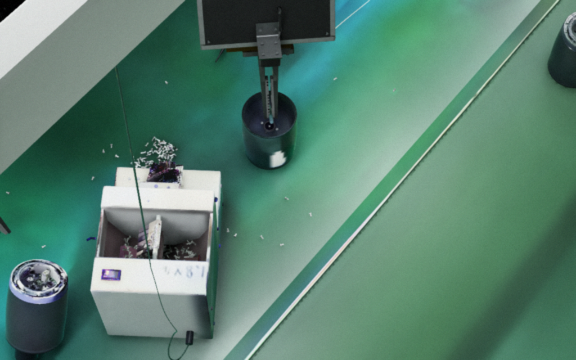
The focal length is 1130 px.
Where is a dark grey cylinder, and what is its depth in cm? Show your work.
Position in the image: (30, 279)
Edge pixels: (5, 309), (66, 310)
Size in pixels = sqrt((66 - 5)**2 + (310 - 309)**2) = 61 px
Real size ~ 7.0 cm
Depth = focal length * real size / size in pixels = 1130 * 7.0 / 61 = 129.7 cm
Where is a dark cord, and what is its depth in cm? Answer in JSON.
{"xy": [125, 113], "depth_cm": 79.6}
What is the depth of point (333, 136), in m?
1.506
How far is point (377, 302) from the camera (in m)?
1.409
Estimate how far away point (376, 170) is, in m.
1.484
